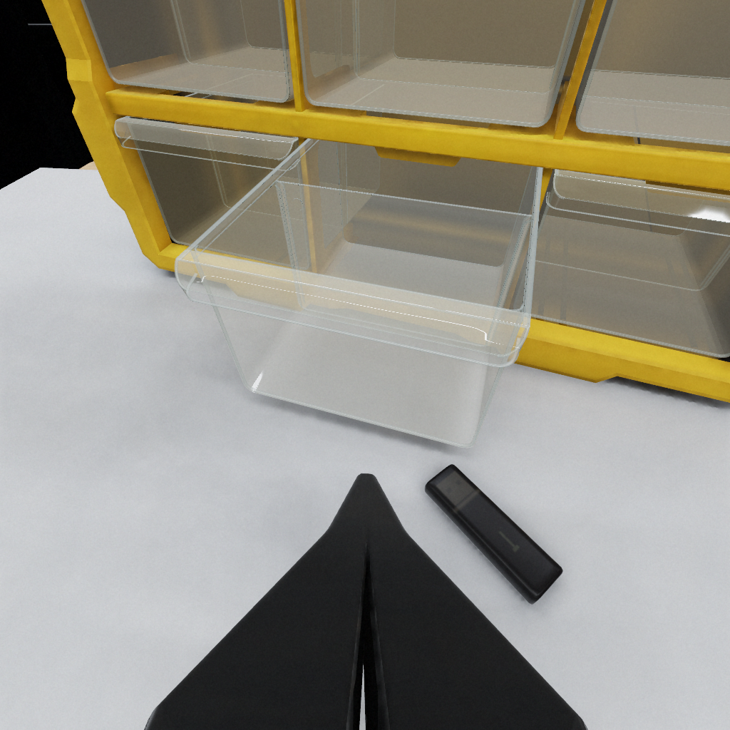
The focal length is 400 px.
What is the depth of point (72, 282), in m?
0.301
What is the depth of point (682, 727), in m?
0.127
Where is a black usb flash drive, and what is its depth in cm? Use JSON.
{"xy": [463, 497], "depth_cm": 17.2}
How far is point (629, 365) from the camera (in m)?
0.215
